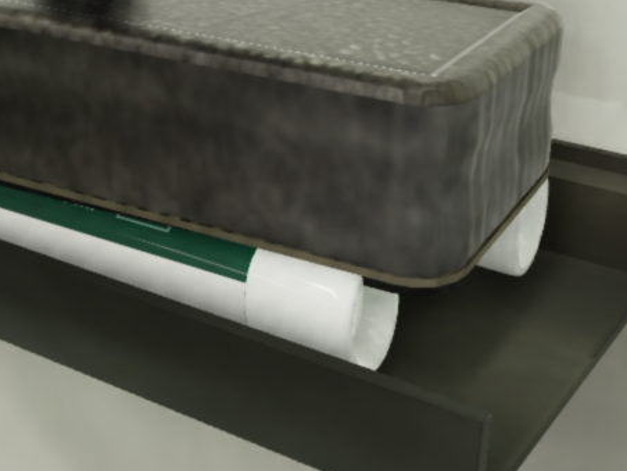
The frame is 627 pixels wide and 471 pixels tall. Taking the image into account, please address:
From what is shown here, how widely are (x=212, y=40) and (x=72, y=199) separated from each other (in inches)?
1.43

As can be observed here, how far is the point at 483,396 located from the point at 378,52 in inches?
1.93

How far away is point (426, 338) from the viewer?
16.1 centimetres

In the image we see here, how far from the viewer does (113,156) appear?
0.15m

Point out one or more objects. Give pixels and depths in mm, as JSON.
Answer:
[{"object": "pen holder", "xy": [544, 335], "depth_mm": 161}, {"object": "eraser", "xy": [261, 68], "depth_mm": 134}]

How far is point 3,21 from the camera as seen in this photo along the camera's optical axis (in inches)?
6.03

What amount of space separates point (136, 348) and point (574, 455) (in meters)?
0.10

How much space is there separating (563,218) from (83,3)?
8.6cm

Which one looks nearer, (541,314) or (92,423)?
(541,314)

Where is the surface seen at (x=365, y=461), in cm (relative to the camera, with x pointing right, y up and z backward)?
(0.6, -2.8, -13.1)

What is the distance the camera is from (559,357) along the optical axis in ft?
0.51

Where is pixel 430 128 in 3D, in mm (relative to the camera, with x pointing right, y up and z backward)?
(14, 13, -125)

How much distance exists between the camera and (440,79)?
0.13m

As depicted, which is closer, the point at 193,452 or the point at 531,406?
the point at 531,406

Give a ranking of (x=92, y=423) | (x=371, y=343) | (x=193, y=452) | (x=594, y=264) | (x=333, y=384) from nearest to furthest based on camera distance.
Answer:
(x=333, y=384)
(x=371, y=343)
(x=594, y=264)
(x=193, y=452)
(x=92, y=423)

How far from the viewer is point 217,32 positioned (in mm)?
147

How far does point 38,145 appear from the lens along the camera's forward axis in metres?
0.16

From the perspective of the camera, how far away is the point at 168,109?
144 millimetres
